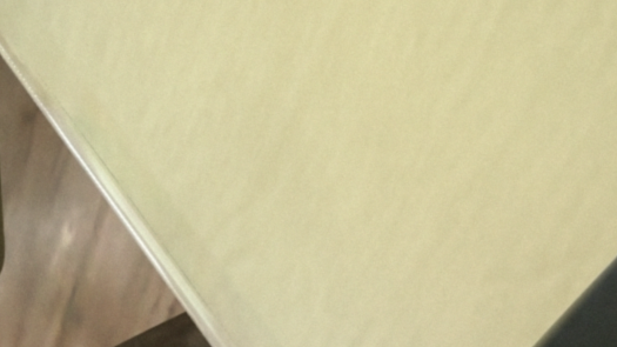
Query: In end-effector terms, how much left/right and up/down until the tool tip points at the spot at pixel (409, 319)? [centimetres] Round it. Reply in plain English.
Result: 1 cm to the right and 14 cm down, then it's aligned.
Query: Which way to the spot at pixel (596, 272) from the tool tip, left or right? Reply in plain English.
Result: Should be right.
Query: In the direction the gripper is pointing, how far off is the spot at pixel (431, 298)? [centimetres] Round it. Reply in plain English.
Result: About 29 cm.
